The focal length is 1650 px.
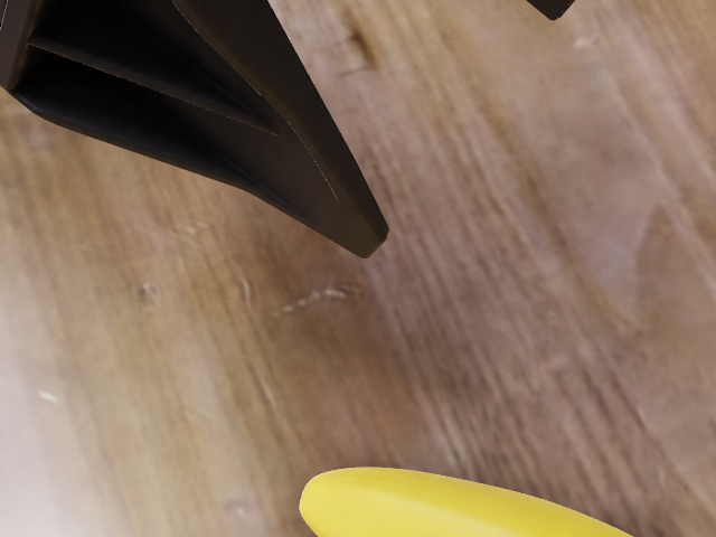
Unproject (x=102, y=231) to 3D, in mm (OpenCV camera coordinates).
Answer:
(-68, -10, 437)

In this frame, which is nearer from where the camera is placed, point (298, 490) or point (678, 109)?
point (298, 490)

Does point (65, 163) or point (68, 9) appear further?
point (65, 163)

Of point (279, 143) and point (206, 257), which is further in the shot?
point (206, 257)

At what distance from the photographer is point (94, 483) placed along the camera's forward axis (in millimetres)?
398

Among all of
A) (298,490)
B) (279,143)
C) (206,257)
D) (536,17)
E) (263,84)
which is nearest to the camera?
(263,84)

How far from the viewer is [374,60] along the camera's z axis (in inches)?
18.13

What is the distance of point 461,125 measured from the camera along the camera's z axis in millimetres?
446

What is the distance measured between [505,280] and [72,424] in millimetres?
114

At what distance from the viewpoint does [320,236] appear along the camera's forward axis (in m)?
0.43

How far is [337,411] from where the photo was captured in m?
0.40

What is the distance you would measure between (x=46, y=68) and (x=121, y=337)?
0.11m

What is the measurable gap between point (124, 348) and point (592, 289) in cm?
11.9

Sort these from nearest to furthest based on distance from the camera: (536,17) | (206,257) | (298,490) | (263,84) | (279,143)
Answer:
1. (263,84)
2. (279,143)
3. (298,490)
4. (206,257)
5. (536,17)

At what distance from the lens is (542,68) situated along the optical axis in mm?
455

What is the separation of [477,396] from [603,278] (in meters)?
0.05

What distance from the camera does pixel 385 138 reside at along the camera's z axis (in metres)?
0.45

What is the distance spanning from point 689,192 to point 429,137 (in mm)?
71

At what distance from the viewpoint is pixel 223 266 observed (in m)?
0.43

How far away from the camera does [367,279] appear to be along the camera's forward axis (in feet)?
1.39

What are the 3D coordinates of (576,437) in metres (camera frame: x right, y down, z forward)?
(0.052, 0.041, 0.395)

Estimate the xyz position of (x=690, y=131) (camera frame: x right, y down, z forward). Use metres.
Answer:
(0.089, -0.037, 0.440)

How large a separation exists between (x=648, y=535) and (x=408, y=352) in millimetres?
74
